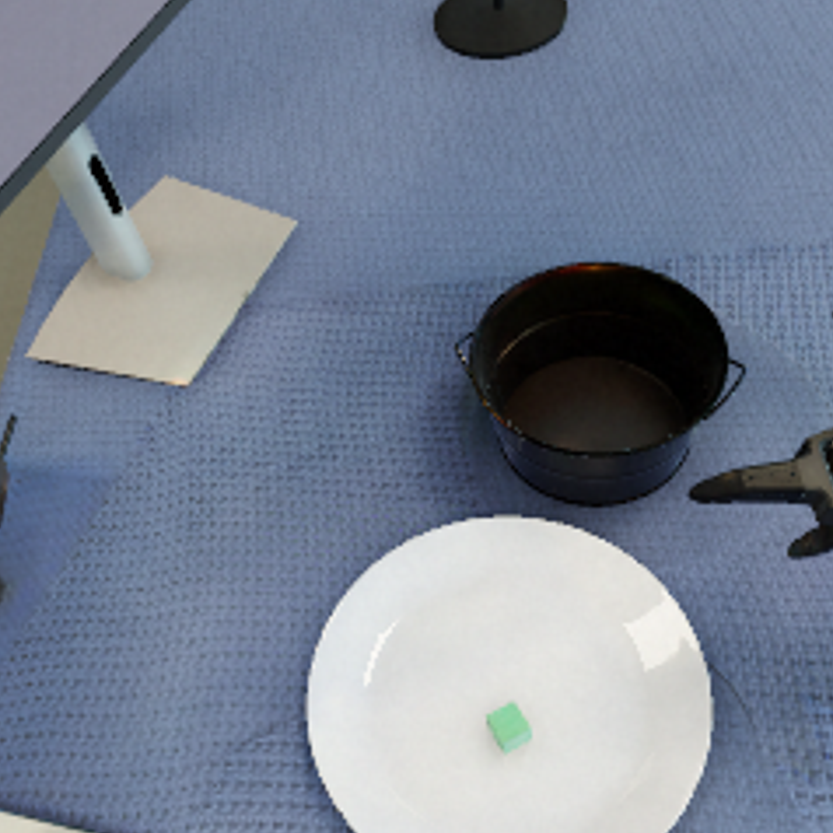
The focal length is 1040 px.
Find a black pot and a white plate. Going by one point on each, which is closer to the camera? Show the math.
Black pot: pixel (554, 397), depth ≈ 78.5 cm
White plate: pixel (463, 806), depth ≈ 61.6 cm
Compare the depths: 61.6 < 78.5
Answer: white plate
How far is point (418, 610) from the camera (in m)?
0.697
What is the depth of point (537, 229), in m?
0.900
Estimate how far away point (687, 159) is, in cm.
92.4
